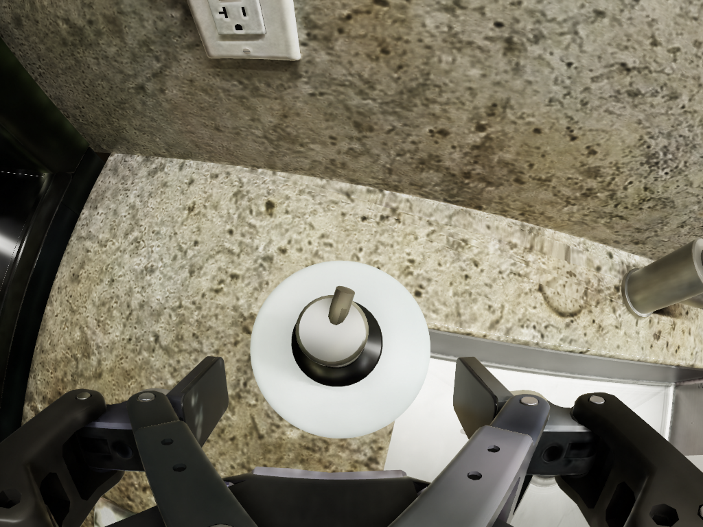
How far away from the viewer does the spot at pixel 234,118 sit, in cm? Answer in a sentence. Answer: The estimated depth of the spot at pixel 234,118 from the camera is 26.8 cm.
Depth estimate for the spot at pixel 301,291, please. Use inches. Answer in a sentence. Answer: The spot at pixel 301,291 is at a depth of 4.6 in.
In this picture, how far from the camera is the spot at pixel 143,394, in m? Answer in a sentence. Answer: The range from the camera to the spot at pixel 143,394 is 0.076 m.
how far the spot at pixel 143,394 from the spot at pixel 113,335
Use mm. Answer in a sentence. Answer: Between the spot at pixel 143,394 and the spot at pixel 113,335, the distance is 276 mm.
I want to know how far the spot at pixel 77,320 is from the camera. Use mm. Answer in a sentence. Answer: The spot at pixel 77,320 has a depth from the camera of 286 mm.
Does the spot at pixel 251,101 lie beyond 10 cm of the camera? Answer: yep
